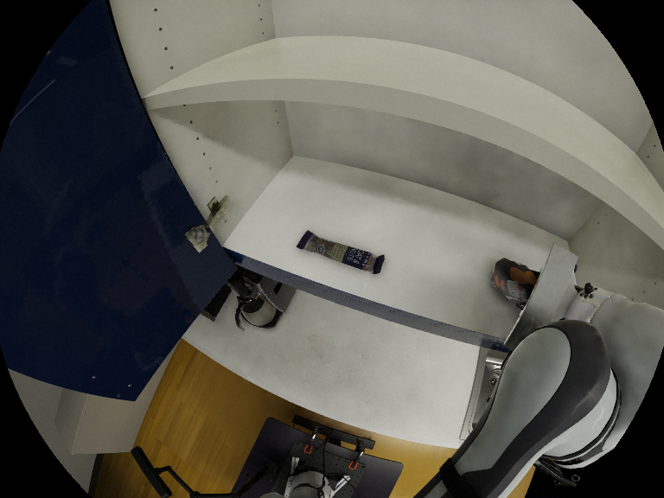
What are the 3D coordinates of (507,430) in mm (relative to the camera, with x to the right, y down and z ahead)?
(114, 118, 92)

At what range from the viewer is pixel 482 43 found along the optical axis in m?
0.239

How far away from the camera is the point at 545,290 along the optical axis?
18.8 centimetres

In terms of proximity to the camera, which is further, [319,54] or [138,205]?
[138,205]

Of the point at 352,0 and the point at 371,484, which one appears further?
the point at 371,484

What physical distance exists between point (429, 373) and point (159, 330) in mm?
975

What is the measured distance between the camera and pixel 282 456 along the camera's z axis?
690mm

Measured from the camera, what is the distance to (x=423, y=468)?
1.148 meters

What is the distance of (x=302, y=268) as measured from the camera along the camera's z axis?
432 mm

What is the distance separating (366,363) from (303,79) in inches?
38.85

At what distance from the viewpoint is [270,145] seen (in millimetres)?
513

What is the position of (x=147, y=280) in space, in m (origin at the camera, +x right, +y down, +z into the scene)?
(-0.304, 0.052, 0.308)

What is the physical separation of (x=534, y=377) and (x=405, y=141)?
498 mm

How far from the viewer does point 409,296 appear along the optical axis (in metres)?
0.394

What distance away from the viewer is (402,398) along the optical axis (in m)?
0.813

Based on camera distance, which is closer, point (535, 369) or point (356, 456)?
point (535, 369)

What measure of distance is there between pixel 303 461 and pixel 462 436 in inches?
26.28
